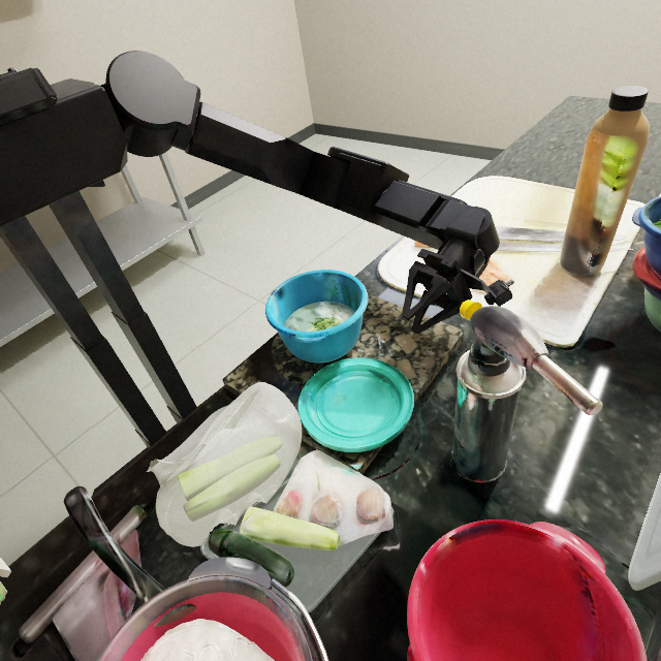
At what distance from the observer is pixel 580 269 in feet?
2.881

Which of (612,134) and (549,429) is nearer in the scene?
(549,429)

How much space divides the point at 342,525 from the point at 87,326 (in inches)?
24.65

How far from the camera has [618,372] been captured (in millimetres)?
721

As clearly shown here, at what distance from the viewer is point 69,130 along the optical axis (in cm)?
64.1

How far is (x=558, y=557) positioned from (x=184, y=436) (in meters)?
0.552

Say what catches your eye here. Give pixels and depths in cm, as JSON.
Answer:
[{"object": "brown bottle", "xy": [586, 228], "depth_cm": 82.5}, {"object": "blow torch", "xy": [495, 403], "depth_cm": 51.6}, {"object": "blue bowl", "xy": [297, 288], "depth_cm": 83.9}, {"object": "saucepan", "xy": [91, 522], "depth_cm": 54.0}, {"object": "translucent plastic bag", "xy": [216, 471], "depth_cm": 59.5}, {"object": "teal round lid", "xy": [367, 402], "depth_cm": 71.4}]

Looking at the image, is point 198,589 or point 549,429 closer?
point 198,589

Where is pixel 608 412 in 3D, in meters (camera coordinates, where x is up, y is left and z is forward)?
(-0.118, -0.399, 0.673)

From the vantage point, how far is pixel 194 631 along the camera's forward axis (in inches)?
18.42

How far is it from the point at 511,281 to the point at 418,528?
1.172ft

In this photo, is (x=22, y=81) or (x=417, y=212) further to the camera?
(x=417, y=212)

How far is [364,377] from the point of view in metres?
0.752

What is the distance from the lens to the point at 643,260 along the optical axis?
29.68 inches

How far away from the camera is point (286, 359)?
32.00 inches

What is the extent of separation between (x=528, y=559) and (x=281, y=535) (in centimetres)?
29.1

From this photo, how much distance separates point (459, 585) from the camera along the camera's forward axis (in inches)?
17.79

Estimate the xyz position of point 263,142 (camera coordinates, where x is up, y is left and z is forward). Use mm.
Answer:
(320, 113, 797)
